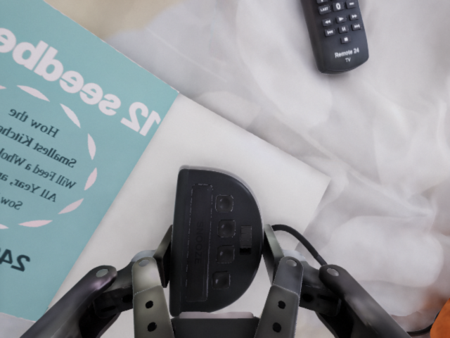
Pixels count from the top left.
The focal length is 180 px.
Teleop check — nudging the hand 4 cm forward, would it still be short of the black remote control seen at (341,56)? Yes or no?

Yes.

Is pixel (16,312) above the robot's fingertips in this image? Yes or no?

No.

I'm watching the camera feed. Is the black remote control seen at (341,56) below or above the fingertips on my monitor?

Above.

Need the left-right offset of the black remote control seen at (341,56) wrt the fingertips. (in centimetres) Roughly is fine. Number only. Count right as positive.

12

